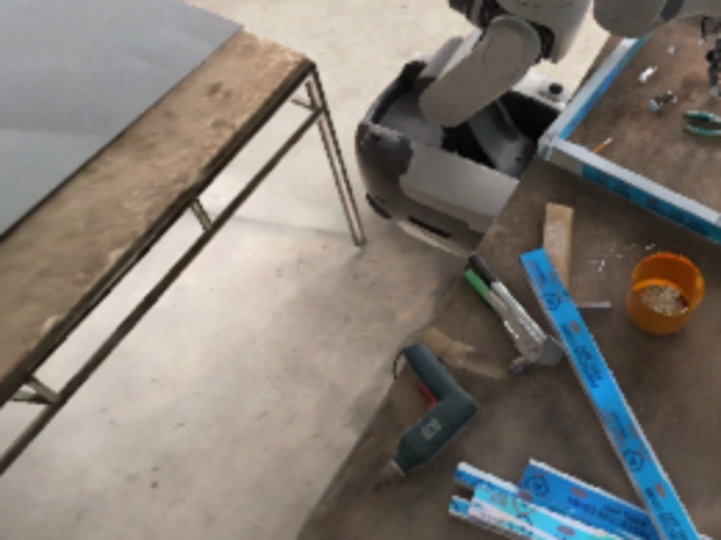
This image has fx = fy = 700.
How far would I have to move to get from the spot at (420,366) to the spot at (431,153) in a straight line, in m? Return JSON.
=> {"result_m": 1.012}
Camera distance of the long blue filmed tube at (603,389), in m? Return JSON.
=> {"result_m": 1.086}
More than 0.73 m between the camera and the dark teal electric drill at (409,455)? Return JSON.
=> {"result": true}
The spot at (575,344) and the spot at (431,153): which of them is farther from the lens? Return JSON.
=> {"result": "spot at (431,153)"}
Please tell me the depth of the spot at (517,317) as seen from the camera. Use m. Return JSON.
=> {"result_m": 1.209}
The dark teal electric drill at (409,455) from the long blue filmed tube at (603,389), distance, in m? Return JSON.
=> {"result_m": 0.327}
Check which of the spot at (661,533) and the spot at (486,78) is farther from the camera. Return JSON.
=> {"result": "spot at (486,78)"}
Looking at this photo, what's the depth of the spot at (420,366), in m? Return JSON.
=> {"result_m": 1.177}
